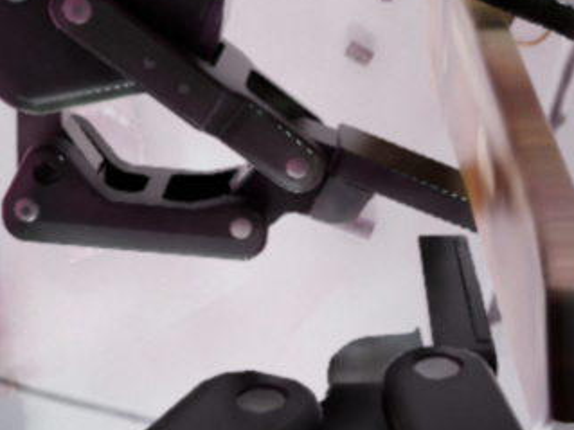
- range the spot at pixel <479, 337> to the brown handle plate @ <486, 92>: 9 cm
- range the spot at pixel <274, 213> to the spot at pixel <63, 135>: 5 cm
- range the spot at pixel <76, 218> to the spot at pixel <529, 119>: 12 cm
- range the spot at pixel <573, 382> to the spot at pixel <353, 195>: 12 cm
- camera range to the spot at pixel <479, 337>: 13 cm
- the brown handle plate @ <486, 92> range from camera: 22 cm
